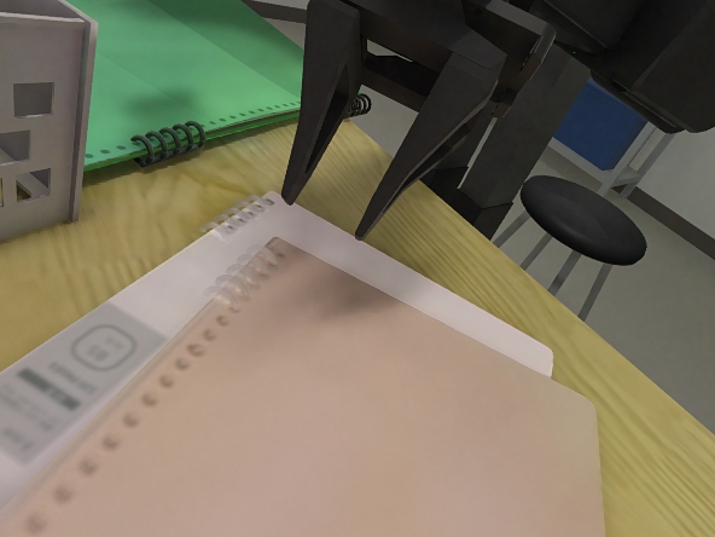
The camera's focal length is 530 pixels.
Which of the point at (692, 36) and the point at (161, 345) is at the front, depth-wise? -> The point at (161, 345).
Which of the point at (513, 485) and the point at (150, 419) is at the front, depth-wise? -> The point at (150, 419).
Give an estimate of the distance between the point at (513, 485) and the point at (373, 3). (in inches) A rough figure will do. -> 8 inches.
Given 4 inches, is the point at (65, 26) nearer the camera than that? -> Nope.
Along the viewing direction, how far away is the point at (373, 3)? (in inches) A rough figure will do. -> 8 inches.
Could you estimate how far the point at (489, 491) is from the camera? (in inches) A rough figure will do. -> 8 inches.
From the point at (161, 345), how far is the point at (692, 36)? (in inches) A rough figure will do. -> 15 inches.
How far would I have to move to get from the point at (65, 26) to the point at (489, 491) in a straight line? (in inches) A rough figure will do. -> 9 inches.
